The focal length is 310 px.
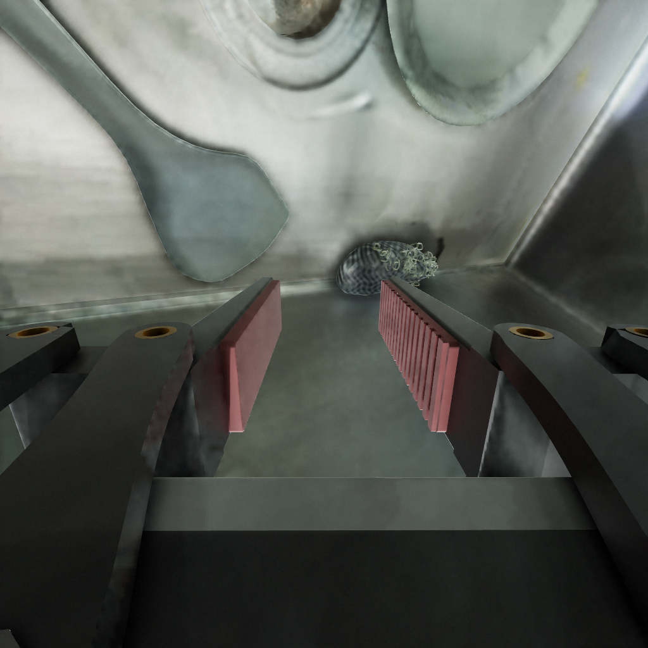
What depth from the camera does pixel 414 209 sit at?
30.6 centimetres

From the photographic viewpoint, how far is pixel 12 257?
0.19 m

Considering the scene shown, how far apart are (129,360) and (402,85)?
0.27 meters

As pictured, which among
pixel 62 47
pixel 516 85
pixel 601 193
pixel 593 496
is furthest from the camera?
pixel 601 193

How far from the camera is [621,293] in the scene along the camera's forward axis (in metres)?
0.34

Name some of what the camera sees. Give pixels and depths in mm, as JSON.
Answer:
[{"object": "grey spatula", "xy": [209, 223], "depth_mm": 221}, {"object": "dark grey scourer", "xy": [385, 259], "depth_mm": 288}]

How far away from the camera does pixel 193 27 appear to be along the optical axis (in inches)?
6.41

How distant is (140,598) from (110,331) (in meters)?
0.25

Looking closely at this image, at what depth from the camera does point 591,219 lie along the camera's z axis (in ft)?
1.16

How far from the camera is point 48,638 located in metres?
0.01

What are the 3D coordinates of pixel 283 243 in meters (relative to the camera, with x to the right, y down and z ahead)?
(-0.034, -0.068, 0.267)

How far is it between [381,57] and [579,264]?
12.88 inches

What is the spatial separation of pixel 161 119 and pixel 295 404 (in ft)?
0.62

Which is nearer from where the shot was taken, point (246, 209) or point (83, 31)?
point (83, 31)

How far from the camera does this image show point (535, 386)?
36 millimetres

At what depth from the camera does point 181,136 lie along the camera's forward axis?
19.0cm

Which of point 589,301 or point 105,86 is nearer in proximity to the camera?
point 105,86

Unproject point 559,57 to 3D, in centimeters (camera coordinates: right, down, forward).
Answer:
(18.8, -21.2, 24.9)
